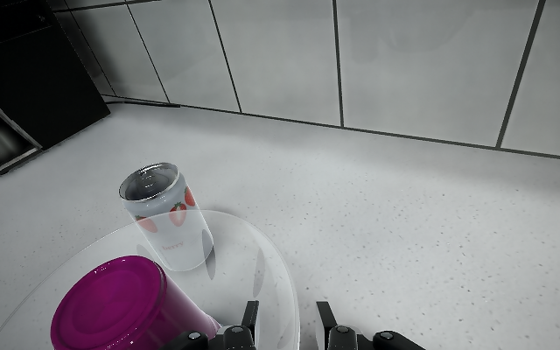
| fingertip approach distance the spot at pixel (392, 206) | 16 cm |
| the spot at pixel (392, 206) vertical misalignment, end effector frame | up by 5 cm |
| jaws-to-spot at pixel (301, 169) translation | right by 2 cm, up by 10 cm, forward by 24 cm |
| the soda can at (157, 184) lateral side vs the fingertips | left |
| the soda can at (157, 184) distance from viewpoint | 28 cm |
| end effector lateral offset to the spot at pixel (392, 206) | right by 12 cm |
